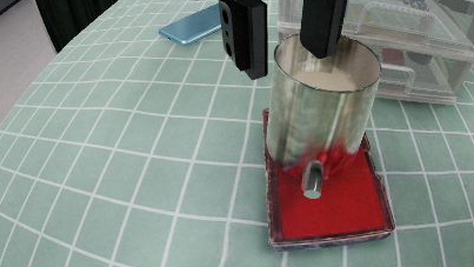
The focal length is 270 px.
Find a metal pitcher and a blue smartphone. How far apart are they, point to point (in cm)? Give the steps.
Metal pitcher: pixel (301, 85), depth ≈ 13.1 cm
Blue smartphone: pixel (186, 31), depth ≈ 35.2 cm
Difference across the image ≈ 15.3 cm
Depth difference = 35.2 − 13.1 = 22.1 cm
Total distance = √(difference across the image² + depth difference²) = √(15.3² + 22.1²) = 26.9 cm
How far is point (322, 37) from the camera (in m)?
0.126
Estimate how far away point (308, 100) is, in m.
0.134
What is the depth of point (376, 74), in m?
0.148
